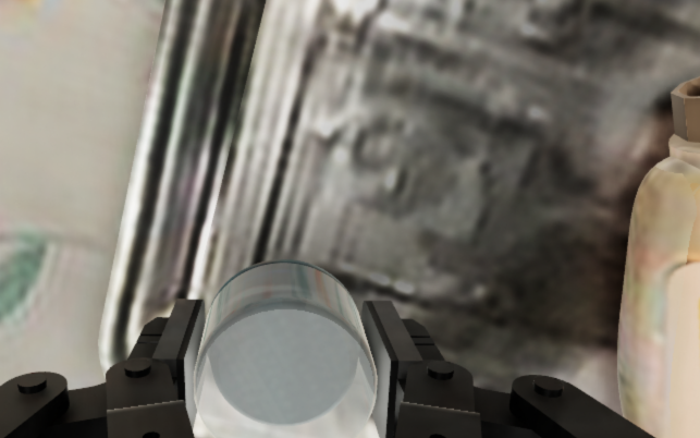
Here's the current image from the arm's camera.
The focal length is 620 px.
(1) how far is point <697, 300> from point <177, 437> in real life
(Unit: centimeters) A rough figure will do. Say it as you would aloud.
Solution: fourteen centimetres
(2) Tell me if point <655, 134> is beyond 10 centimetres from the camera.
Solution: yep
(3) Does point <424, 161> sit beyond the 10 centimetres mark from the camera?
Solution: yep
